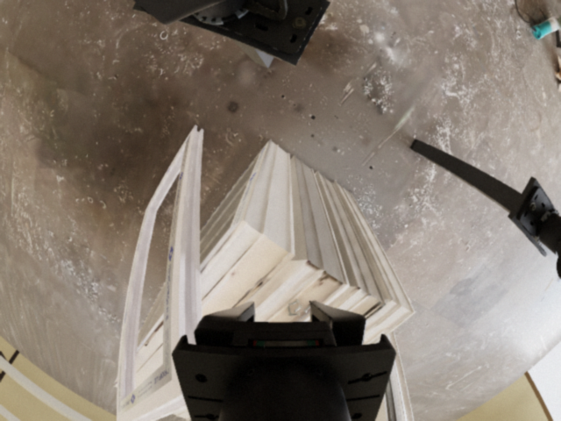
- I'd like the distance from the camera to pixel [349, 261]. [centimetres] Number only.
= 44.5
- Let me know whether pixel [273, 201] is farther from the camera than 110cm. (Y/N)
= N.
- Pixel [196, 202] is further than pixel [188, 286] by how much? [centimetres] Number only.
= 15.6
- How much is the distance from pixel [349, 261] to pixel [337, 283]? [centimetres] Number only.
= 7.5
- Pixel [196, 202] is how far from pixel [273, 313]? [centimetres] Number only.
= 26.6
